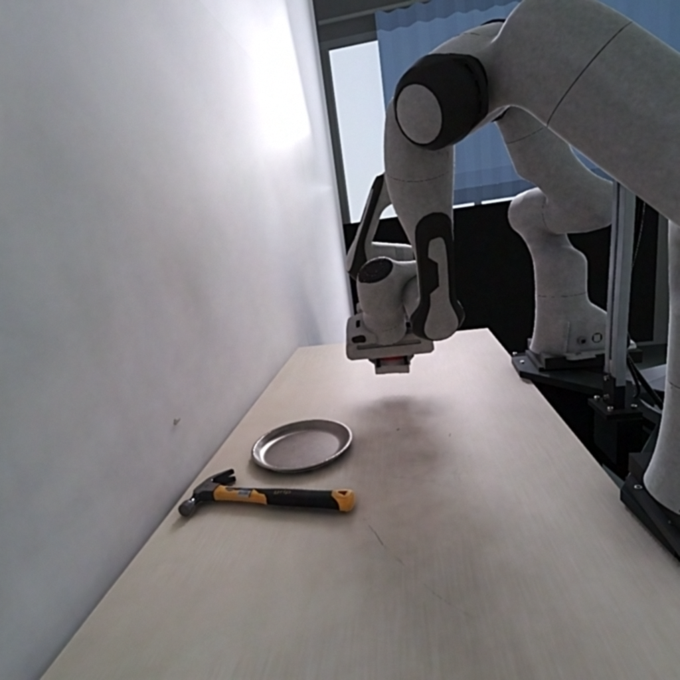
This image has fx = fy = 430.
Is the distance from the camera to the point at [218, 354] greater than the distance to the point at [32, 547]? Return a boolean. true
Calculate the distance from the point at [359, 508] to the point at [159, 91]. 33.2 inches
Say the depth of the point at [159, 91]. 32.6 inches
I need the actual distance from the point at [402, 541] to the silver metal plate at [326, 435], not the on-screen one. 13.9 inches
